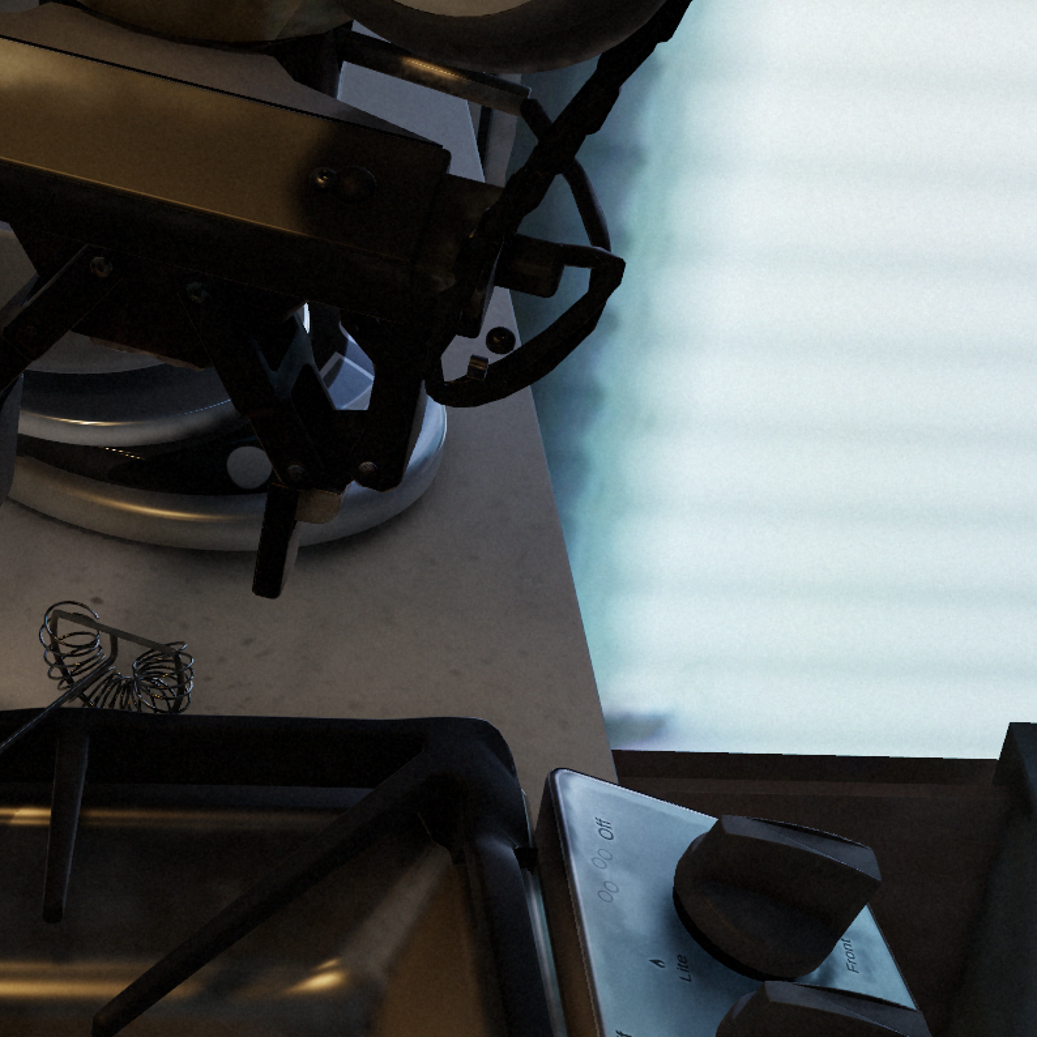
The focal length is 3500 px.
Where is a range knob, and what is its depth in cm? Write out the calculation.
Location: (802, 875)
Edges: (715, 958), (812, 828)
Apparent size = sqrt((812 - 715)^2 + (958 - 828)^2) = 162 px
Physical size ≈ 4.8 cm
Depth = focal length * physical size / apparent size = 3500 * 4.8 / 162 = 103.7 cm
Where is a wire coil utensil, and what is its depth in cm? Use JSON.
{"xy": [139, 674], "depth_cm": 103.1}
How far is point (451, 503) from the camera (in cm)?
120.9
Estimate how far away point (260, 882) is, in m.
0.98
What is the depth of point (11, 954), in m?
1.04
